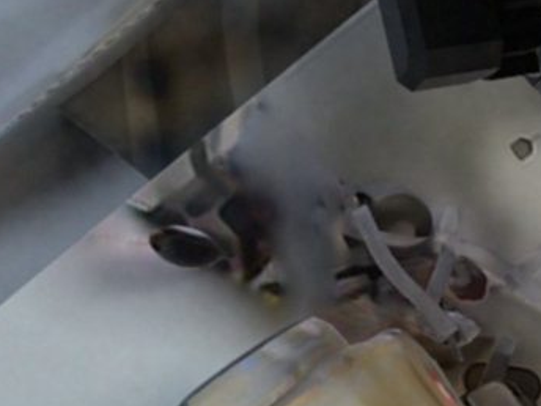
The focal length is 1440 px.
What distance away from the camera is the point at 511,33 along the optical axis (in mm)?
598

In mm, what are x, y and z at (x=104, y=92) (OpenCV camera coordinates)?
(-110, -73, 968)

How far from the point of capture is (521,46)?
597 mm

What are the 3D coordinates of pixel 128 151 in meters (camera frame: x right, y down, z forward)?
(-0.095, -0.034, 0.973)

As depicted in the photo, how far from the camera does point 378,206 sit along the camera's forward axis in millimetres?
797

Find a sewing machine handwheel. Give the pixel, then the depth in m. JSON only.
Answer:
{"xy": [214, 398], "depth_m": 0.615}

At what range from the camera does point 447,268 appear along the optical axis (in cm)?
77.2

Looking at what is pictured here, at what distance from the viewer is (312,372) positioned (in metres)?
0.61

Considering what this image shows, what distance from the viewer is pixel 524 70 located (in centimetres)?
61.6

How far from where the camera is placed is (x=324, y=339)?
63.3 centimetres

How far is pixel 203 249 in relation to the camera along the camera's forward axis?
0.76 m
